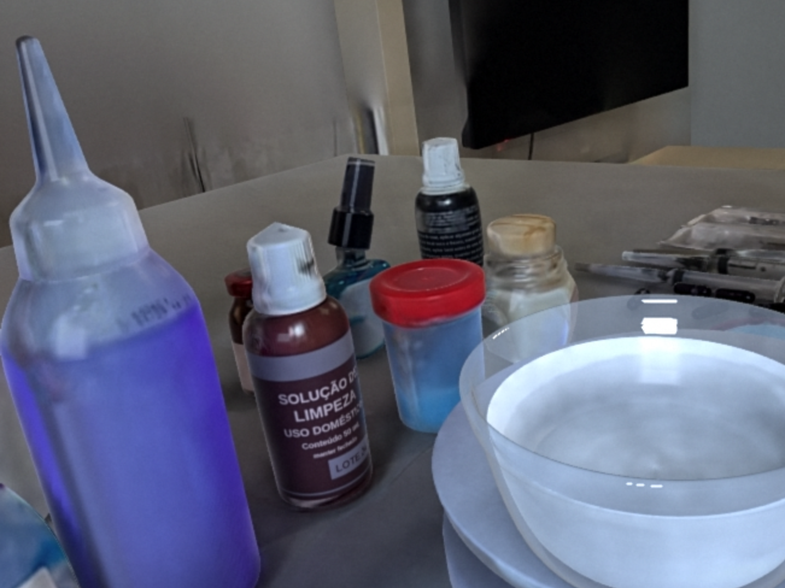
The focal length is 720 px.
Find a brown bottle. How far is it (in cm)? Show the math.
Pixel: (291, 365)
Endpoints: (259, 412), (360, 393)
Size in the image = √((360 - 259)² + (412 - 393)²) = 103 px
True size ≈ 3.3 cm
Distance = focal length · true size / size in the image = 720 · 3.3 / 103 = 23.1 cm
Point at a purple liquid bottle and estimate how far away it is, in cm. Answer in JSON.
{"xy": [147, 371], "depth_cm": 17.2}
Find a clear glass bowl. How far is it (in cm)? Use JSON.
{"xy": [726, 437], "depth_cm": 17.0}
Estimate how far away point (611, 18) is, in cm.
164.9
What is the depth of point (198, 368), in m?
0.185
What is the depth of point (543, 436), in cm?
17.6
